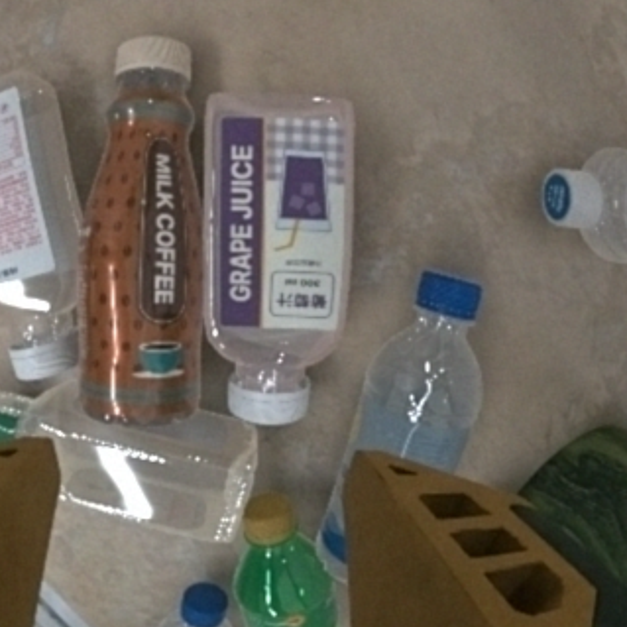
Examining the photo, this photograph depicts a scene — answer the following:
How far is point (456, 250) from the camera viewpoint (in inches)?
9.86

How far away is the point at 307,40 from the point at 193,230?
12.4 centimetres

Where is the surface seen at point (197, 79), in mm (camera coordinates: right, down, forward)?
(-53, -121, 211)

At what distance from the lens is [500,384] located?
0.273 metres

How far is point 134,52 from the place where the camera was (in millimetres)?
172

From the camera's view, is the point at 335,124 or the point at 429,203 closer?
the point at 335,124

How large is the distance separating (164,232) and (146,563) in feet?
0.757

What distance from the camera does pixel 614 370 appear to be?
28.7 centimetres

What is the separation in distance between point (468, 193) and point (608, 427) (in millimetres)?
201

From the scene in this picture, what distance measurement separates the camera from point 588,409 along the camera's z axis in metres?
0.290

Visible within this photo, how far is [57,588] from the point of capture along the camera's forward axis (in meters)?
0.265

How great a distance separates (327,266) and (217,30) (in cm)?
13.7

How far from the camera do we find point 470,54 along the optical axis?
0.228 meters

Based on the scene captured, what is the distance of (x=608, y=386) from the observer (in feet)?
0.948

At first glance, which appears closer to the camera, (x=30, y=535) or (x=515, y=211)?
(x=30, y=535)

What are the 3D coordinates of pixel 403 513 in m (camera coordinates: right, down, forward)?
(0.015, 0.031, 0.067)

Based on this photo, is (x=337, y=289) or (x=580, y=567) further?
(x=337, y=289)
